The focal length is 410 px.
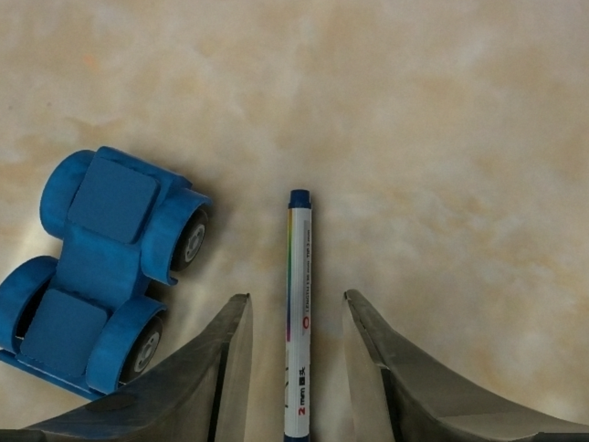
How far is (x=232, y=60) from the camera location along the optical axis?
0.638 ft

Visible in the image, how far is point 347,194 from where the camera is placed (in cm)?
18.4

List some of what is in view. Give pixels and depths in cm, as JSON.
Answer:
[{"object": "white marker", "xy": [299, 321], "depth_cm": 16.6}, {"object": "blue toy", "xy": [135, 227], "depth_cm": 14.8}]

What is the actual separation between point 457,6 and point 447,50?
22 mm

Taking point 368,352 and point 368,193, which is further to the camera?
point 368,193

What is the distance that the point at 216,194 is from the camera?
0.609 ft

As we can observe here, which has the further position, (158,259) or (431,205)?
(431,205)

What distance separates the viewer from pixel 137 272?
155mm

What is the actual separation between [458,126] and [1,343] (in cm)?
20.7

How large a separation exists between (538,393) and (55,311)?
0.197m

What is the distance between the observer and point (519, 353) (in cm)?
17.2

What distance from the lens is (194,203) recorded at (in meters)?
0.157

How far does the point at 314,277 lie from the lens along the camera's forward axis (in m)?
0.179

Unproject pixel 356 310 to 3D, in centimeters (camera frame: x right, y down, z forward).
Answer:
(1.9, 2.7, 12.2)

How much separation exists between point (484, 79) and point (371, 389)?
15.7 cm

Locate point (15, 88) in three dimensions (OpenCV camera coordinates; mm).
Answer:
(-131, -62, 195)

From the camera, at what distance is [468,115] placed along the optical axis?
18.8 cm

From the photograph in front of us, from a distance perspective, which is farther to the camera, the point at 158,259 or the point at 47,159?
the point at 47,159
